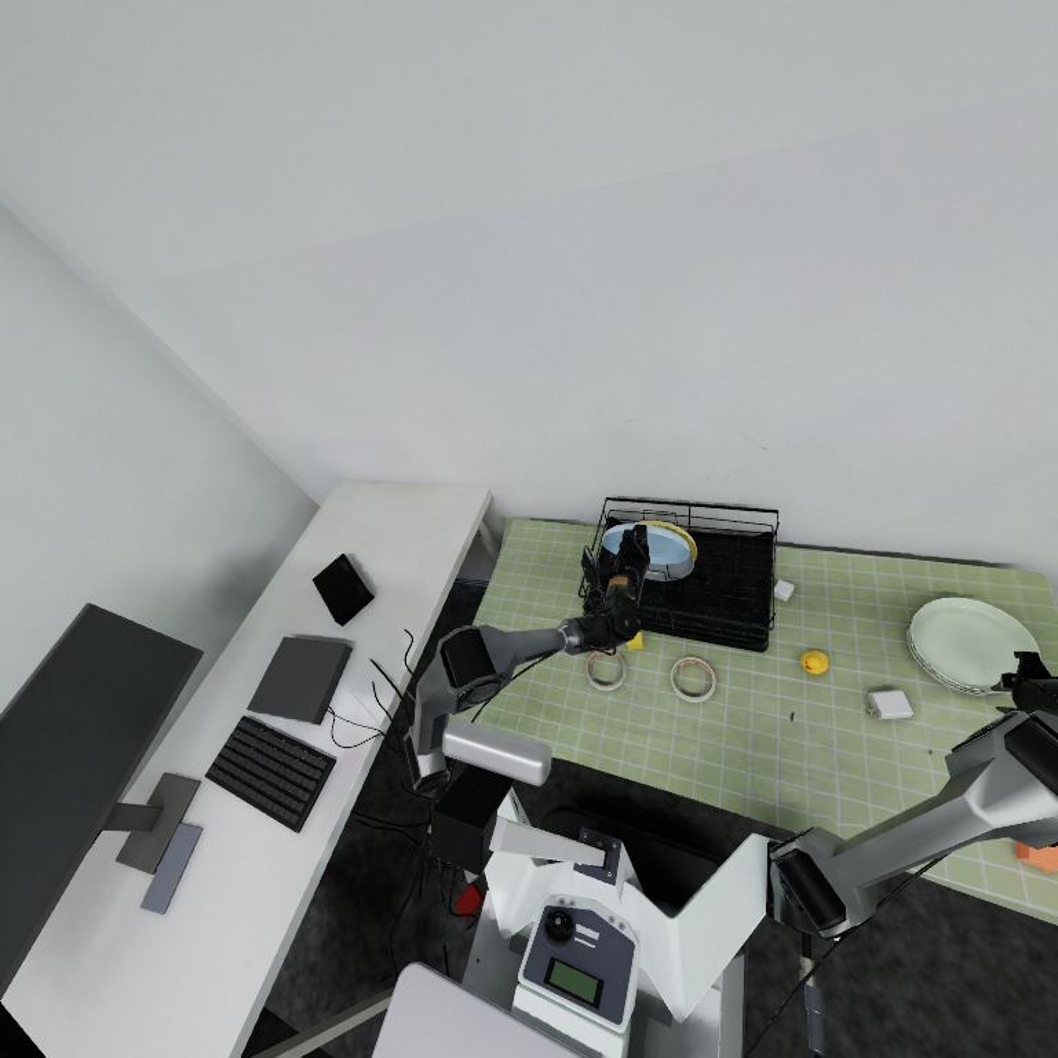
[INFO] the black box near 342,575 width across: 11.9 centimetres
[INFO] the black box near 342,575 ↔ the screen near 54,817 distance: 70.2 centimetres
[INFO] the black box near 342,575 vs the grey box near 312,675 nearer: the grey box
